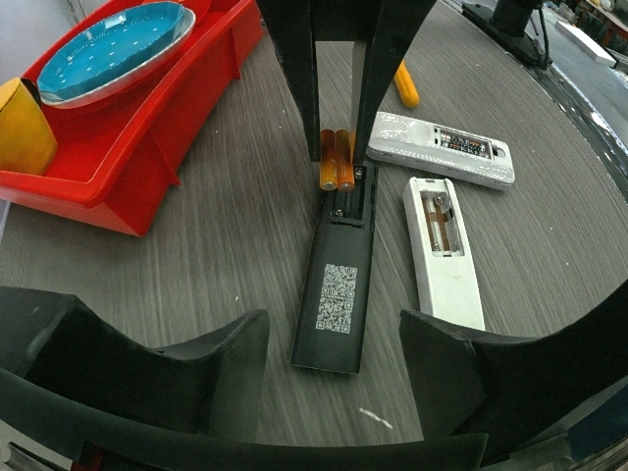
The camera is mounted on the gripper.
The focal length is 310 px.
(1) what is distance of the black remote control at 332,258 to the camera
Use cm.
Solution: 18.6cm
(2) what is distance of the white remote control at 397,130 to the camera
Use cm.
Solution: 22.8cm
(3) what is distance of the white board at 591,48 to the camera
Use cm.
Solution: 41.4cm
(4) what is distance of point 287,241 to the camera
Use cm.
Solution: 20.8cm
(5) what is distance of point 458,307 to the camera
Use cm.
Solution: 16.5cm
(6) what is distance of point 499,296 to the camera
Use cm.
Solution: 18.9cm
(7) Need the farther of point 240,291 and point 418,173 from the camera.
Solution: Point 418,173
